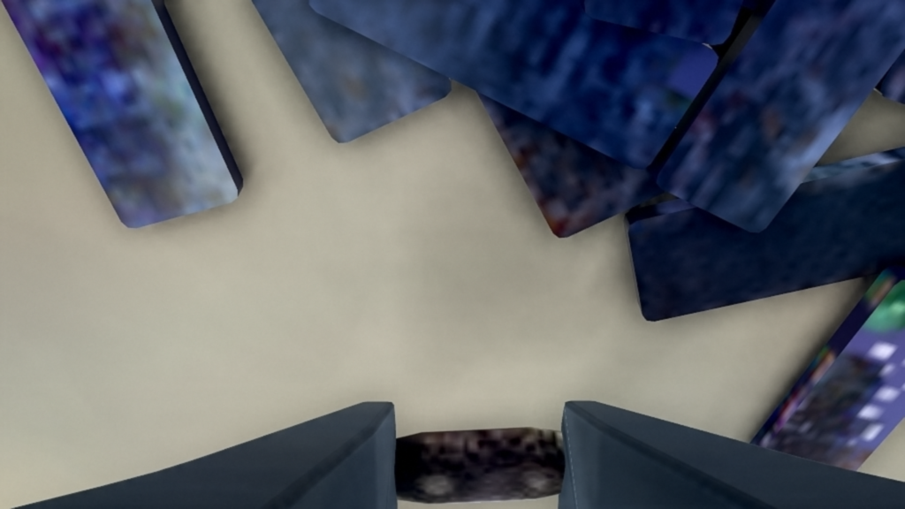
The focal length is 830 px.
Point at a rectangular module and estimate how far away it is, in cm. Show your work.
Pixel: (154, 173)
Endpoints: (69, 126), (189, 61)
Size in pixels = √((189 − 69)² + (126 − 61)²) = 136 px
True size ≈ 1.1 cm
Depth = focal length × true size / size in pixels = 830 × 1.1 / 136 = 6.7 cm
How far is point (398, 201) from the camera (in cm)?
7.0
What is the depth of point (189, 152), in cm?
6.5
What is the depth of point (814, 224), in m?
0.07
